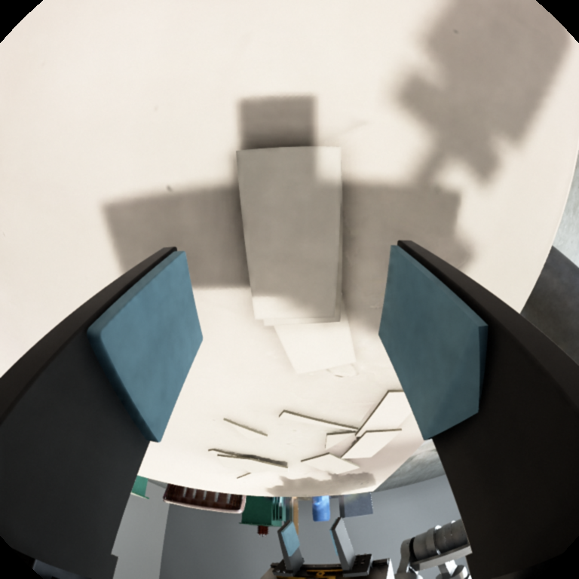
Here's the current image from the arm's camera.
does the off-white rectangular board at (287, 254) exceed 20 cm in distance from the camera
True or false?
false
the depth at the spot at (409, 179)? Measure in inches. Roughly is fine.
Roughly 4 in.
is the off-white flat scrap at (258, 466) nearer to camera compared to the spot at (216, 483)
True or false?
true
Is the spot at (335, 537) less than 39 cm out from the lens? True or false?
true
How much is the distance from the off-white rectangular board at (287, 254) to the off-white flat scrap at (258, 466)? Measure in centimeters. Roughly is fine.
Just about 25 cm.
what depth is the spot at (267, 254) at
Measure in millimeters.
Roughly 101 mm from the viewpoint.
